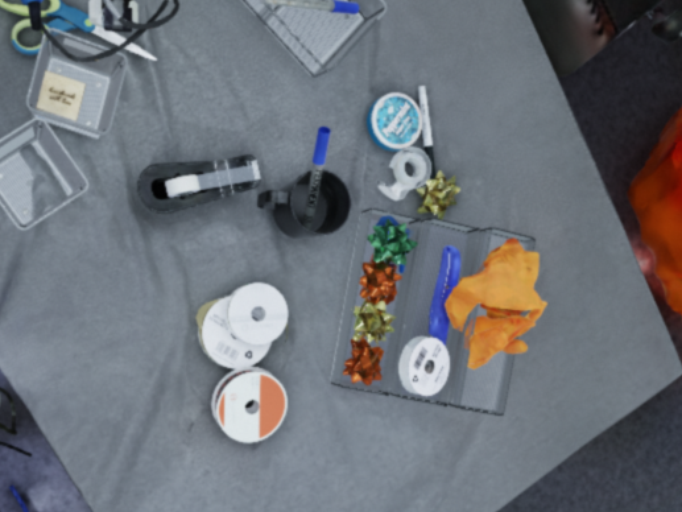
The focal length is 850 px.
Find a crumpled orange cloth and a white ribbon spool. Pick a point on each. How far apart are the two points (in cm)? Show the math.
Crumpled orange cloth: at (504, 277), depth ≈ 114.0 cm
White ribbon spool: at (227, 350), depth ≈ 113.8 cm
Offset across the image ≈ 38.6 cm
Depth offset = 114.0 - 113.8 = 0.2 cm
Distance = sqrt(offset across the image^2 + depth offset^2) = sqrt(38.6^2 + 0.2^2) = 38.6 cm
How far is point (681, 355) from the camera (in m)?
2.292
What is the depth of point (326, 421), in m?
1.212
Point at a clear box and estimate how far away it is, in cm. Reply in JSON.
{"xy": [13, 181], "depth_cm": 105.5}
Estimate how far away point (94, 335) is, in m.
1.104
